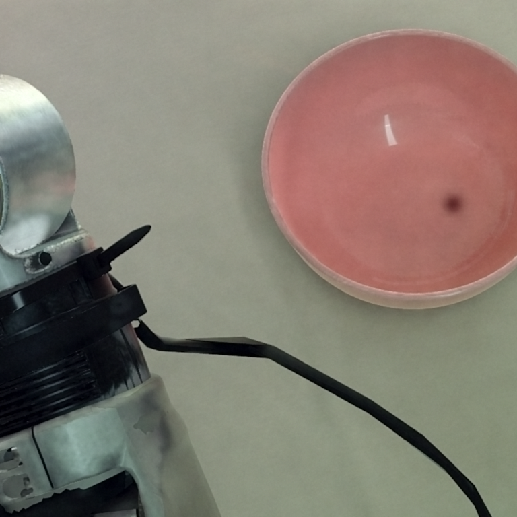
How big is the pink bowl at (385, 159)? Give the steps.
Physical span ≈ 13.3 cm
Edges: (311, 63), (515, 268)
Span in pixels = √((515 - 311)² + (268 - 63)²) = 289 px
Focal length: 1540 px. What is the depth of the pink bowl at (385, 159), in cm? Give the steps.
Depth = focal length × physical span / span in pixels = 1540 × 13.3 / 289 = 70.9 cm
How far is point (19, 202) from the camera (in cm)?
44.5
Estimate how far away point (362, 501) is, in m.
0.67
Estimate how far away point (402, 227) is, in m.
0.72
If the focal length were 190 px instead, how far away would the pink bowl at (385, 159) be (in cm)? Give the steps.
Depth = focal length × physical span / span in pixels = 190 × 13.3 / 289 = 8.7 cm
